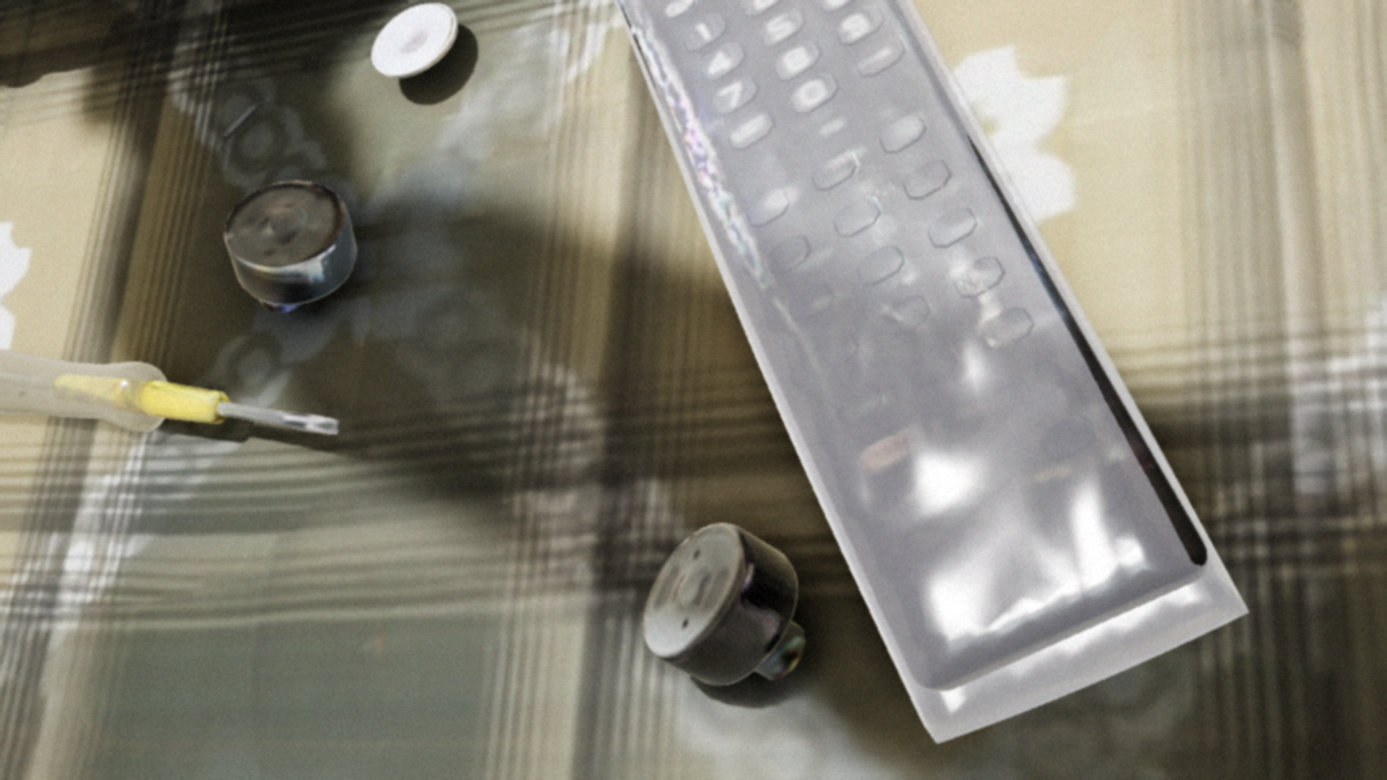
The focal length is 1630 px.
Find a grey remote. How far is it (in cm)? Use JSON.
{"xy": [1107, 565], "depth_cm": 24.5}
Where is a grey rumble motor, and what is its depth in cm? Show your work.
Location: (294, 226)
Endpoints: (233, 263), (350, 224)
Span in pixels = sqrt((350 - 233)**2 + (263 - 224)**2) = 123 px
True span ~ 2.6 cm
Distance from the camera = focal length * true span / span in pixels = 1630 * 2.6 / 123 = 34.5 cm
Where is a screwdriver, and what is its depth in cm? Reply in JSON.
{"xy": [138, 382], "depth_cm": 35.6}
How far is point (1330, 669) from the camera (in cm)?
24.5
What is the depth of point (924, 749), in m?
0.27
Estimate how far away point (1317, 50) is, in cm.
28.1
